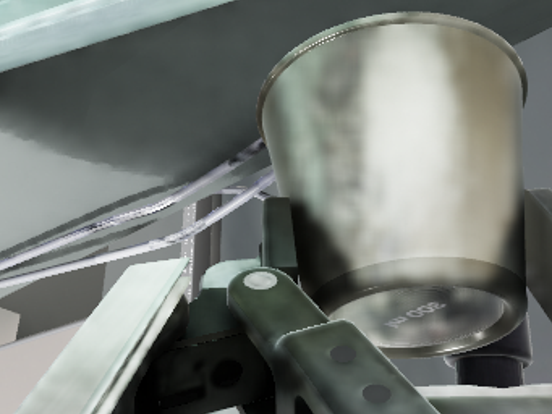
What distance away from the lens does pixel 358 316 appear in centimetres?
15.9

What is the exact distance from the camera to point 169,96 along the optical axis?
288 millimetres

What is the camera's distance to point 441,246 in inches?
5.53

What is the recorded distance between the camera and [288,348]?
0.327 ft

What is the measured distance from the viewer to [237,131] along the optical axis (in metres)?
0.310

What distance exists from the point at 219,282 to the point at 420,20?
0.248ft

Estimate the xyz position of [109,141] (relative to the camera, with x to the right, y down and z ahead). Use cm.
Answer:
(-7.7, -3.0, 31.4)

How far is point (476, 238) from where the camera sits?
143 millimetres

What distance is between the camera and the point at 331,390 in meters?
0.090

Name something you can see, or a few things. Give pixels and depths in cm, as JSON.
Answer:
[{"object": "metallic cup", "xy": [399, 245], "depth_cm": 14.1}]

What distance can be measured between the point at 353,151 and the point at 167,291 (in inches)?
2.24

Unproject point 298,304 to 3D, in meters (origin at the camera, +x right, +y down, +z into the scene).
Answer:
(0.004, 0.016, 0.116)

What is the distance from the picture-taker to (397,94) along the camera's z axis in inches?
6.00
